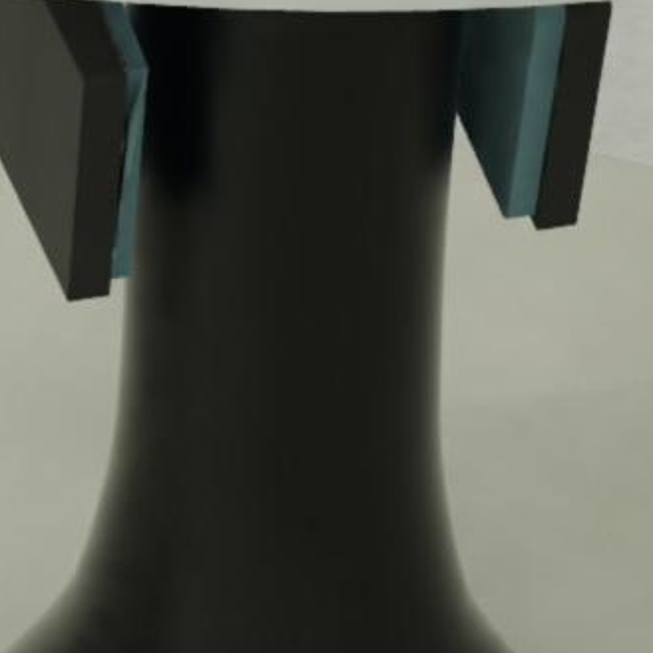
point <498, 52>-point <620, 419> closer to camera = Point <498, 52>.
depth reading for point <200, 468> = 57.6 cm.
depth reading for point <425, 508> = 58.8 cm.
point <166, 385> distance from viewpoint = 57.4 cm.
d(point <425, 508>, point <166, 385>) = 3.2 cm.
